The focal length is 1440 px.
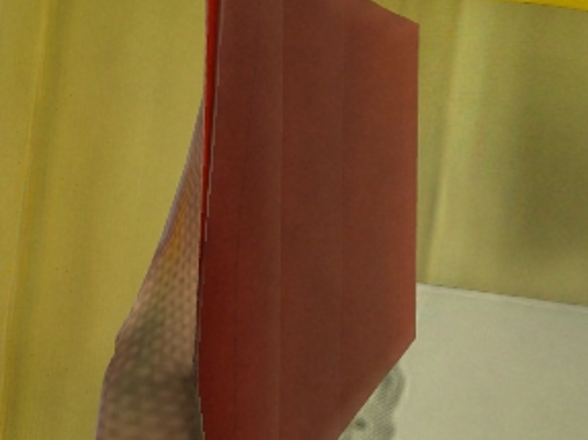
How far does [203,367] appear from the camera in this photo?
0.138 meters

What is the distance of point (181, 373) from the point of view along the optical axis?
116 mm

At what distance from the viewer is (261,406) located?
15.9 centimetres

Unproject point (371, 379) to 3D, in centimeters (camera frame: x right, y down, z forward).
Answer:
(1.4, 2.8, 25.7)

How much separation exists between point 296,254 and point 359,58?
0.064m

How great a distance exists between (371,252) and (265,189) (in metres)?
0.098

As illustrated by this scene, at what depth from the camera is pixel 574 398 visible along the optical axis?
1.294 feet

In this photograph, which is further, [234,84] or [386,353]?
[386,353]

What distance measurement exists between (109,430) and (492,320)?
0.969 feet

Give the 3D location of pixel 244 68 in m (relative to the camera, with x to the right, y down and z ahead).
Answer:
(-0.005, -0.015, 0.142)

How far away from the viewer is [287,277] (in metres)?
0.175

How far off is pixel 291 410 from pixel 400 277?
118mm

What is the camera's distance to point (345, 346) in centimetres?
22.7

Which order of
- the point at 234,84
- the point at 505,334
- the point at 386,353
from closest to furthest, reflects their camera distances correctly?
the point at 234,84
the point at 386,353
the point at 505,334

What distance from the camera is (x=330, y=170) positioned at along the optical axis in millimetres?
209

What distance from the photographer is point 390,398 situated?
0.405 m

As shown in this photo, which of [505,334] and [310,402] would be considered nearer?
[310,402]

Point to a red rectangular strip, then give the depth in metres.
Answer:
(322,86), 0.199 metres
